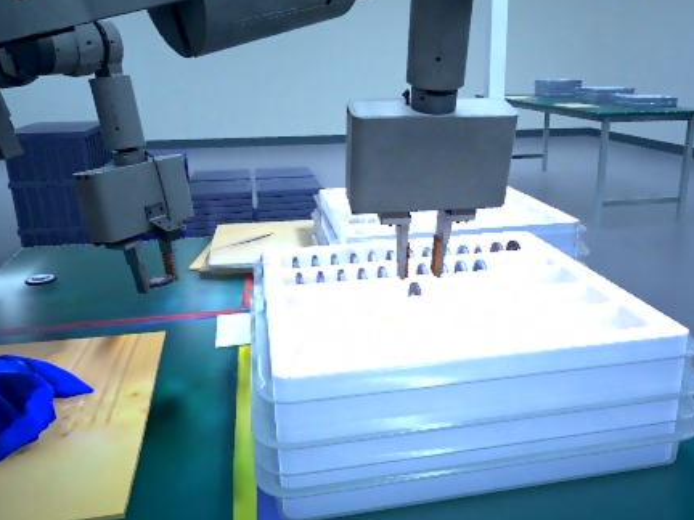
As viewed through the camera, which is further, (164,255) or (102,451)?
(164,255)

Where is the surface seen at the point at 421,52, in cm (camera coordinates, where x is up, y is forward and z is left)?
(15.6, 48.3, -5.7)

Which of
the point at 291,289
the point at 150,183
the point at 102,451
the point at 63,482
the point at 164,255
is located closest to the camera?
the point at 63,482

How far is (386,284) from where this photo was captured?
0.64 metres

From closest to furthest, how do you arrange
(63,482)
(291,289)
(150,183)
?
(63,482)
(291,289)
(150,183)

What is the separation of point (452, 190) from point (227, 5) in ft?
0.93

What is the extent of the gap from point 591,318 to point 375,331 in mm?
194

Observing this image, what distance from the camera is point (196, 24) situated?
31.0 centimetres

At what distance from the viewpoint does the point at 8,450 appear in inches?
21.92

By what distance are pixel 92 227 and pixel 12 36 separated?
1.879ft

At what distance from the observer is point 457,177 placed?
534mm

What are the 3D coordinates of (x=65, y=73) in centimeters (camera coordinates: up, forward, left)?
(20.9, 76.0, 31.3)

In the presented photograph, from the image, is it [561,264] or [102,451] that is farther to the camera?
[561,264]

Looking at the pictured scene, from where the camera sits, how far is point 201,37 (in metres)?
0.31

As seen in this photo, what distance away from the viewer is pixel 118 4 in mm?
286

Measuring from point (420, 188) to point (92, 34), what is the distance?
1.477ft

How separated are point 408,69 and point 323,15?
164 millimetres

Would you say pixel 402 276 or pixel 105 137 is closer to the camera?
pixel 402 276

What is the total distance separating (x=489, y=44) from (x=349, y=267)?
66.5 centimetres

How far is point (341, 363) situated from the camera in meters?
0.47

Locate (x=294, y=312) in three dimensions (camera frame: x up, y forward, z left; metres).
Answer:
(-0.046, 0.571, 0.044)

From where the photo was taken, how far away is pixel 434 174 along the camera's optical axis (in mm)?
530

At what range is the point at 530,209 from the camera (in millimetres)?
945
